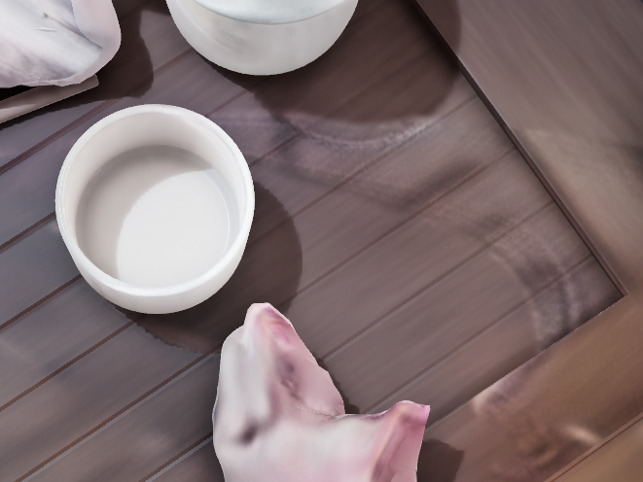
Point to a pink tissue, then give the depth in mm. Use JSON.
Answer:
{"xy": [281, 391], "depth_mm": 650}

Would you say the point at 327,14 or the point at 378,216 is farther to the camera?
the point at 378,216

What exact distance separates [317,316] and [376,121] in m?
0.088

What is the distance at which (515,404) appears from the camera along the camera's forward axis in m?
0.686

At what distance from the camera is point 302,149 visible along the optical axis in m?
0.709

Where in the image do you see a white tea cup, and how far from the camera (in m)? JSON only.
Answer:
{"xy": [172, 204], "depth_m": 0.695}

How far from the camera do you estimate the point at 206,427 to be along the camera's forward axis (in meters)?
0.682

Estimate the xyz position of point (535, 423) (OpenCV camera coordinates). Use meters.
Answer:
(0.088, 0.075, 0.685)

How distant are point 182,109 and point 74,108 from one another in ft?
0.238

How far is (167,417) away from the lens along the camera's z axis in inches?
26.85

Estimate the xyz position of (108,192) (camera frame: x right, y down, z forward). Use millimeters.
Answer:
(-88, -20, 695)

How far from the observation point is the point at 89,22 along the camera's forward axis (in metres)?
0.660

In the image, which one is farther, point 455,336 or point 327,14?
point 455,336

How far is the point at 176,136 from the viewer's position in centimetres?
68.2

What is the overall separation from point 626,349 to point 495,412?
6.2 centimetres

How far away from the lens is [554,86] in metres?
0.715

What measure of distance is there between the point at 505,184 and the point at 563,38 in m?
0.069

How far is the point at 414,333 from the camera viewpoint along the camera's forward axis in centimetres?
69.7
